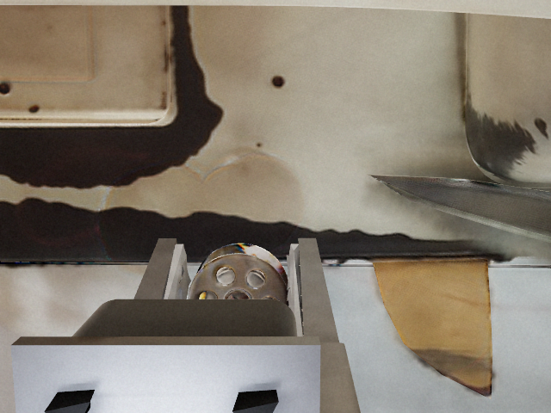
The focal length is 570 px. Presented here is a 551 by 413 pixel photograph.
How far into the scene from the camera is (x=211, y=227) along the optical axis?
6.98 inches

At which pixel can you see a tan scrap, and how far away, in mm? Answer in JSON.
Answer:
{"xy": [442, 323], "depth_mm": 181}

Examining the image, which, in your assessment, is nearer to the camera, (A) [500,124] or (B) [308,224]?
(A) [500,124]

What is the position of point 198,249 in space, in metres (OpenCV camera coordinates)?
(-0.024, 0.014, 0.178)

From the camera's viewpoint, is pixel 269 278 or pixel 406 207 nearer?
pixel 269 278

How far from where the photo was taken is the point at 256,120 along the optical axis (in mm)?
172

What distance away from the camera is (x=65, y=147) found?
17.4 cm

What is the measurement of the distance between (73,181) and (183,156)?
3.5 cm

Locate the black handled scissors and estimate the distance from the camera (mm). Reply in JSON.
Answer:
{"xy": [495, 198], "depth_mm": 170}

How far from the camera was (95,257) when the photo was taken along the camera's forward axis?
17.9 cm

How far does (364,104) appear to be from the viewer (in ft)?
0.56

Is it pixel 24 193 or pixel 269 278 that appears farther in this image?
pixel 24 193

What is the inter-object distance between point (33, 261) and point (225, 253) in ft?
0.23

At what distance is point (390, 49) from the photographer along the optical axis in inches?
6.63

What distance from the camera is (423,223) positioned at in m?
0.18

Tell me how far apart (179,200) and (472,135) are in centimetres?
9.0

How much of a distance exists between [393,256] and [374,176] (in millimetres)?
28

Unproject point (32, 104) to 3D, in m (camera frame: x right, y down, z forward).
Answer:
(-0.076, -0.032, 0.177)

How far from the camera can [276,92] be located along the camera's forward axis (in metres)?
0.17
